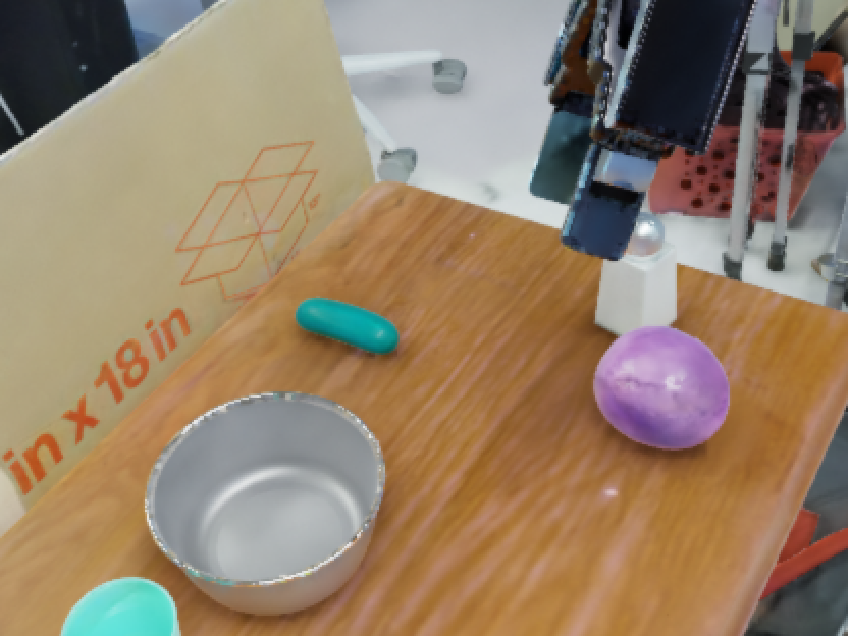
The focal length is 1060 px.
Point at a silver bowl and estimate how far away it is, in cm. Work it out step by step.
Location: (276, 484)
Opposite edges: (192, 580), (352, 411)
Size in pixels = √((352 - 192)² + (580 - 411)²) = 233 px
Real size ≈ 12.0 cm
Depth = focal length · real size / size in pixels = 1060 · 12.0 / 233 = 54.6 cm
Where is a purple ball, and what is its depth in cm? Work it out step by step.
Location: (681, 378)
Opposite edges: (601, 360), (725, 416)
Size in pixels = √((725 - 601)² + (416 - 360)²) = 136 px
Real size ≈ 6.6 cm
Depth = focal length · real size / size in pixels = 1060 · 6.6 / 136 = 51.4 cm
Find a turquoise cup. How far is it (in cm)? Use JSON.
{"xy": [104, 632], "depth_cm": 47.4}
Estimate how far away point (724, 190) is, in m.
1.839
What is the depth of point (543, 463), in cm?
56.5
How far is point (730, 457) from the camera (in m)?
0.551
